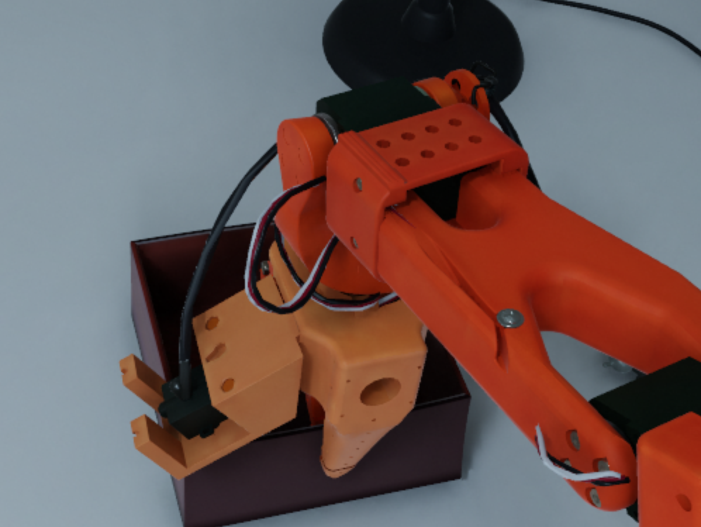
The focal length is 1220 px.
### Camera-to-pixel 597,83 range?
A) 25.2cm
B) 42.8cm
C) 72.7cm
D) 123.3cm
C)

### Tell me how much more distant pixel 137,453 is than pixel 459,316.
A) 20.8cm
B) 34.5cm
A)

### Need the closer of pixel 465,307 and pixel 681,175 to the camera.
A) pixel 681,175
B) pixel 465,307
B)

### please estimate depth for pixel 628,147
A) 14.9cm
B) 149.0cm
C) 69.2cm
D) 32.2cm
C)

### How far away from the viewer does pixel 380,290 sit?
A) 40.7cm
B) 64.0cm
A)

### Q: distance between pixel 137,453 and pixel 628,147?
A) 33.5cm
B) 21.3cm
A)

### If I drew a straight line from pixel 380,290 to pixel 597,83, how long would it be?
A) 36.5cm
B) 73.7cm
A)

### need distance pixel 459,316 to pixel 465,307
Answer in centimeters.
0.3cm

